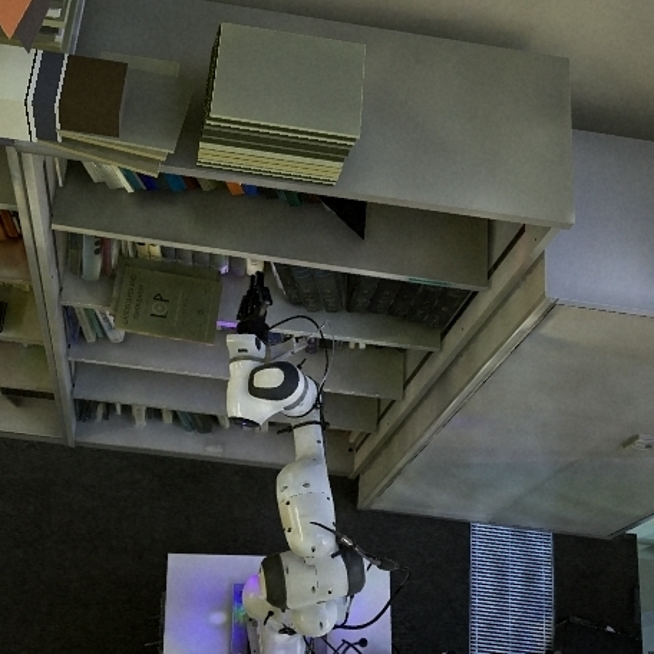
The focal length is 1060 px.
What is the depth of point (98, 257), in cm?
247.6
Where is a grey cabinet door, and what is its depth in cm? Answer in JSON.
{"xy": [600, 379], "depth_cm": 240.8}
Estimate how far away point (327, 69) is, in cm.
176.0
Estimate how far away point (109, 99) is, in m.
1.736
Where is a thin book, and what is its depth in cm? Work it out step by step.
Position in the image: (188, 307)
Edge pixels: (120, 298), (217, 314)
Size in pixels = sqrt((217 - 120)^2 + (314 - 298)^2) = 98 px
Real size: about 23.5 cm
Distance from the camera = focal length * real size / size in pixels = 1060 * 23.5 / 98 = 254.2 cm
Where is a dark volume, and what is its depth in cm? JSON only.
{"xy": [306, 287], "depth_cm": 250.6}
